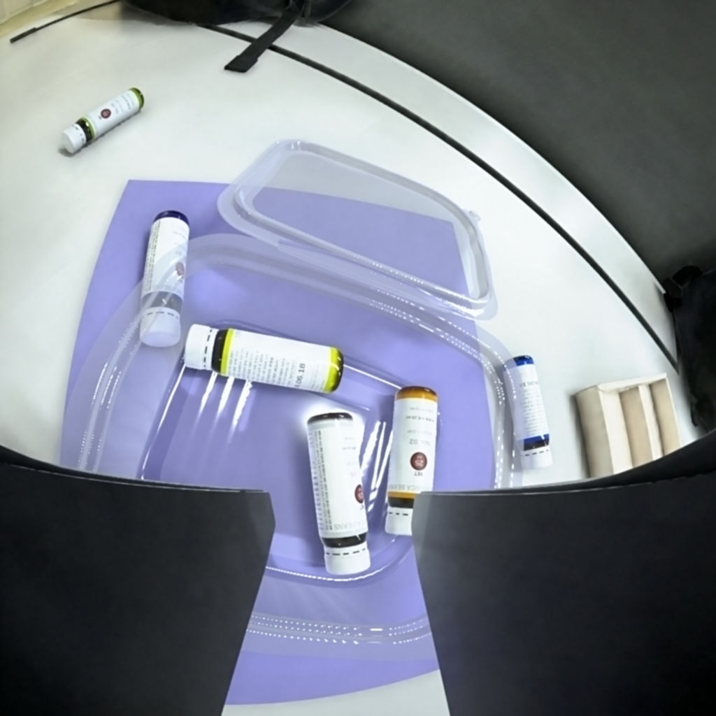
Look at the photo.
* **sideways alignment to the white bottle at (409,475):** 1.2 inches to the right
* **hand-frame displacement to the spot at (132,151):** 6.8 inches to the left, 5.5 inches up and 7.5 inches forward
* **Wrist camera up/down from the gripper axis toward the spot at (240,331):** up
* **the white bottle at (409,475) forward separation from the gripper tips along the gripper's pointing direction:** 3.0 inches
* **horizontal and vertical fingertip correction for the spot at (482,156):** 5.8 inches to the right and 6.1 inches up
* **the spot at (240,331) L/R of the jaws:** left
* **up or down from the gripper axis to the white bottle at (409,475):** down
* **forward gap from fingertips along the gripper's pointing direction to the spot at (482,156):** 13.7 inches
